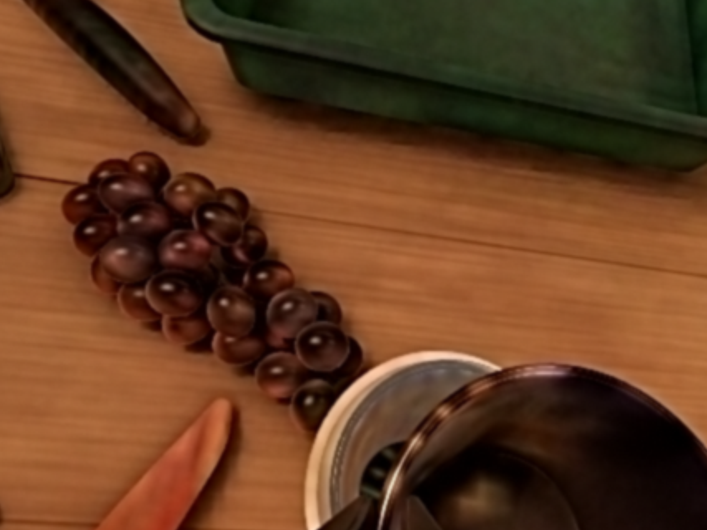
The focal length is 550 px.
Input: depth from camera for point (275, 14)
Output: 36.0 centimeters.
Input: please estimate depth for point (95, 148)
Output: 31.3 centimeters.
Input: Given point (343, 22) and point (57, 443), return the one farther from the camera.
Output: Point (343, 22).
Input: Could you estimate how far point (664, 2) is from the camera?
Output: 40.9 centimeters.
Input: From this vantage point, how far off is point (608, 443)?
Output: 12.6 centimeters.
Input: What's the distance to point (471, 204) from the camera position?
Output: 32.3 centimeters.
